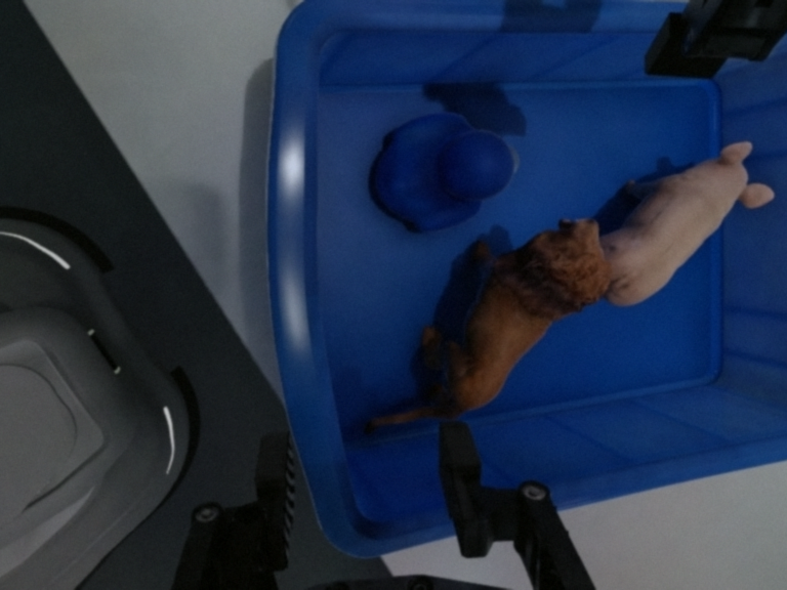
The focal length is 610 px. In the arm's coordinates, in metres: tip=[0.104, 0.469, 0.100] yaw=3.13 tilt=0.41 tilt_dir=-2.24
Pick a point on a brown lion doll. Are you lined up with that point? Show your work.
Brown lion doll: at (498, 334)
Spot straight below the gripper: (336, 424)
Offset right in the image ~ 0.068 m
Offset up in the image ~ 0.021 m
Image right, in the arm's axes = (cos(yaw), sin(yaw)) = (cos(3.13), sin(3.13)) = (-1.000, 0.012)
Image up, in the arm's axes = (-sin(yaw), cos(yaw)) = (-0.012, -1.000)
Move = offset right * image right + offset up * image up = 0.068 * (-1.000, 0.012) + 0.021 * (-0.012, -1.000) = (-0.068, -0.020) m
New position = tip + move = (0.104, 0.469) + (-0.068, -0.020) = (0.036, 0.449) m
Length of the move = sqrt((-0.068)**2 + (-0.020)**2) = 0.071 m
Lined up (within 0.02 m)? 0.071 >= 0.02, so no
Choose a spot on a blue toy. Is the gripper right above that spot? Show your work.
Blue toy: at (460, 173)
Spot straight below the gripper: (336, 424)
Offset right in the image ~ 0.059 m
Offset up in the image ~ 0.082 m
Image right, in the arm's axes = (cos(yaw), sin(yaw)) = (cos(3.13), sin(3.13)) = (-1.000, 0.012)
Image up, in the arm's axes = (-sin(yaw), cos(yaw)) = (-0.012, -1.000)
Move = offset right * image right + offset up * image up = 0.059 * (-1.000, 0.012) + 0.082 * (-0.012, -1.000) = (-0.060, -0.081) m
New position = tip + move = (0.104, 0.469) + (-0.060, -0.081) = (0.044, 0.388) m
Length of the move = sqrt((-0.060)**2 + (-0.081)**2) = 0.101 m
Lined up (within 0.02 m)? 0.101 >= 0.02, so no
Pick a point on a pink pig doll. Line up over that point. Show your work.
Pink pig doll: at (653, 238)
Spot straight below the gripper: (336, 424)
Offset right in the image ~ 0.140 m
Offset up in the image ~ 0.053 m
Image right, in the arm's axes = (cos(yaw), sin(yaw)) = (cos(3.13), sin(3.13)) = (-1.000, 0.012)
Image up, in the arm's axes = (-sin(yaw), cos(yaw)) = (-0.012, -1.000)
Move = offset right * image right + offset up * image up = 0.140 * (-1.000, 0.012) + 0.053 * (-0.012, -1.000) = (-0.141, -0.051) m
New position = tip + move = (0.104, 0.469) + (-0.141, -0.051) = (-0.037, 0.418) m
Length of the move = sqrt((-0.141)**2 + (-0.051)**2) = 0.150 m
Lined up to begin with (within 0.02 m)? 0.150 >= 0.02, so no
